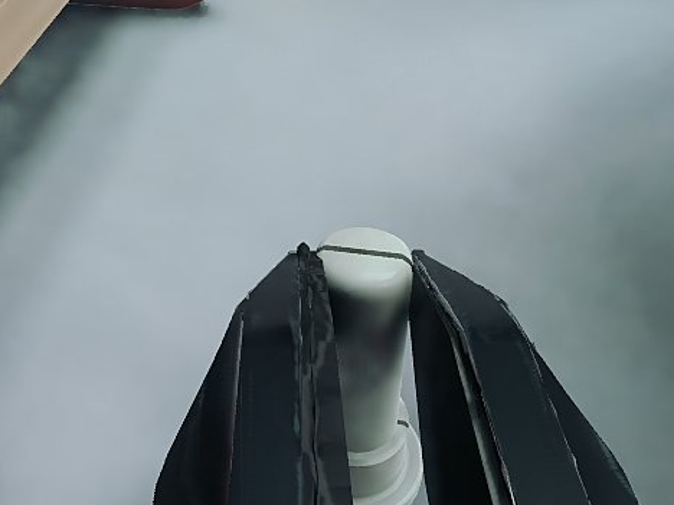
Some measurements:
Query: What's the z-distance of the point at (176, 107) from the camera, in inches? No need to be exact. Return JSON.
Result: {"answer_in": 9}
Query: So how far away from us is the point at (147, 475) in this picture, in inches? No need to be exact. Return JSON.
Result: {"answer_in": 5}
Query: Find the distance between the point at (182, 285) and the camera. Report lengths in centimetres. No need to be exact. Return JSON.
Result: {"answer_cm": 17}
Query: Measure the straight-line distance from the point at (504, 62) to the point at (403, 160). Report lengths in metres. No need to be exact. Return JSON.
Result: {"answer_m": 0.08}
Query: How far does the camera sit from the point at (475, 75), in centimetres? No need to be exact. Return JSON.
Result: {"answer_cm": 25}
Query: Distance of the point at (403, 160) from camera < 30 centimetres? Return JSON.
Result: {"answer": true}
